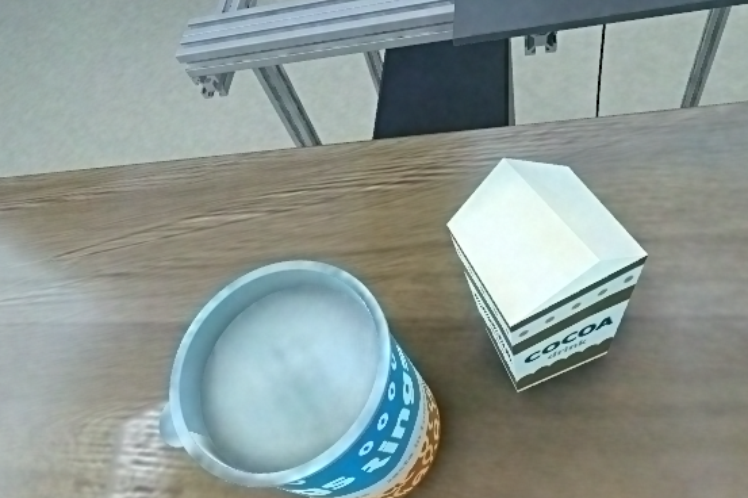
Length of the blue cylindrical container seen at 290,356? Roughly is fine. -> 4 in
